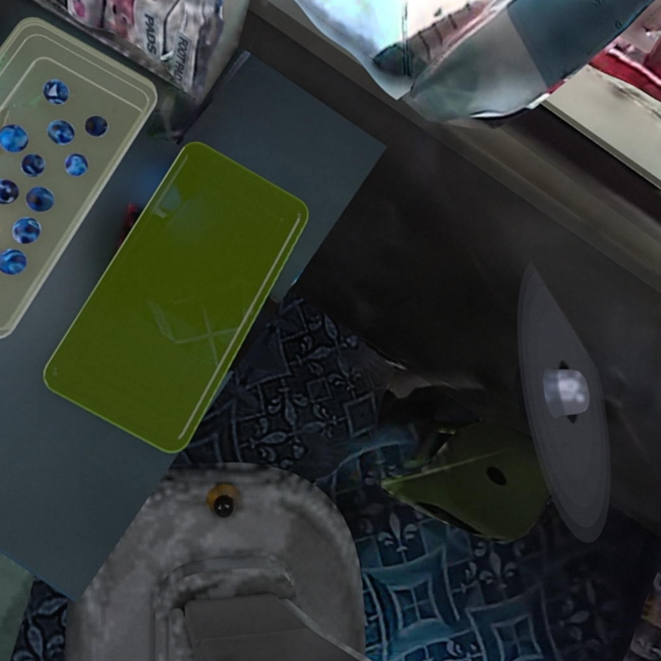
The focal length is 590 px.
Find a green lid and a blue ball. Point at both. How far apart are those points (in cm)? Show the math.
Green lid: at (214, 214), depth ≈ 66.1 cm
Blue ball: at (16, 143), depth ≈ 62.3 cm
Difference across the image ≈ 21.9 cm
Depth difference = 66.1 − 62.3 = 3.8 cm
Straight-line distance = √(difference across the image² + depth difference²) = √(21.9² + 3.8²) = 22.2 cm
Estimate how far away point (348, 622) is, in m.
1.10
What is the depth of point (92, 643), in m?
1.02
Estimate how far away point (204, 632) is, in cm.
78.0
